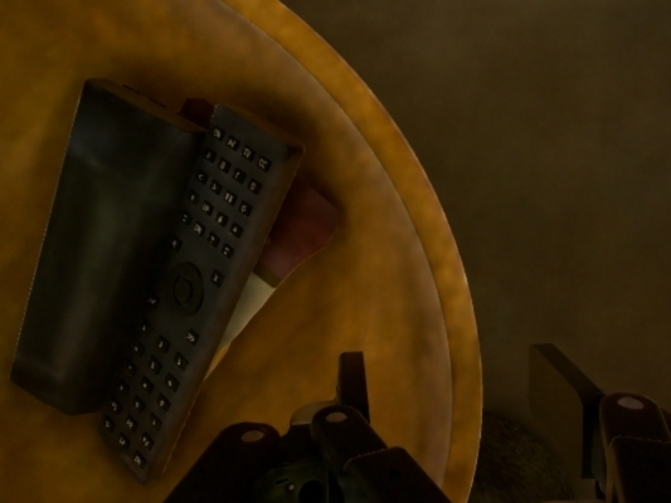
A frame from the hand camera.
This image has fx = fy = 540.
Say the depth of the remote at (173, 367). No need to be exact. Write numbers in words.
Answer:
twenty-five centimetres
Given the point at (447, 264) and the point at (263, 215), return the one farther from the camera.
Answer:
the point at (263, 215)
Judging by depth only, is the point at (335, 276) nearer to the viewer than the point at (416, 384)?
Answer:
no
